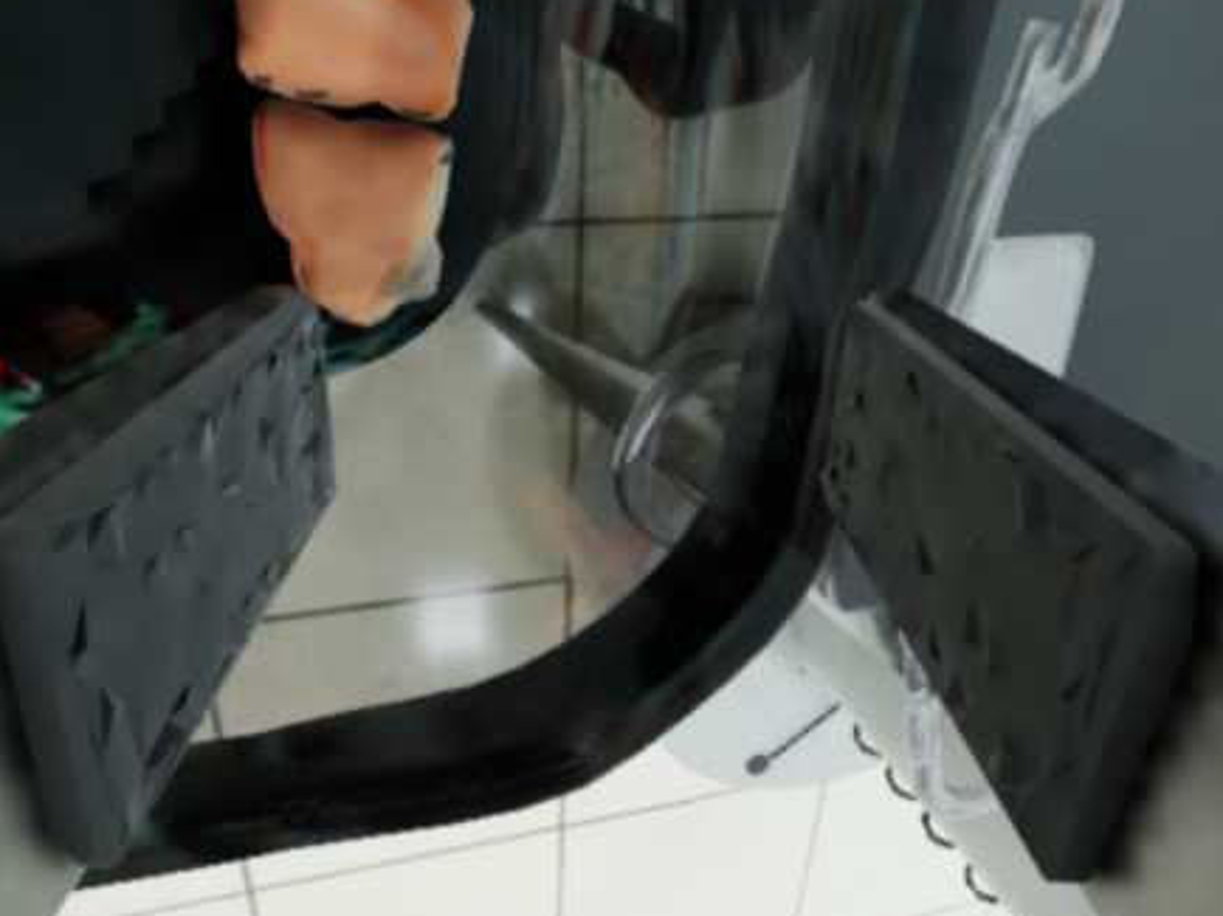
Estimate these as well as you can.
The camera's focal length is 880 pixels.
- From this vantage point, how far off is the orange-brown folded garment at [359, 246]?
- 30.1 cm
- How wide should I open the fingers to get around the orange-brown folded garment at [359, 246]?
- 5.9 cm
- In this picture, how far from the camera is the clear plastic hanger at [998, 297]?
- 27.4 cm
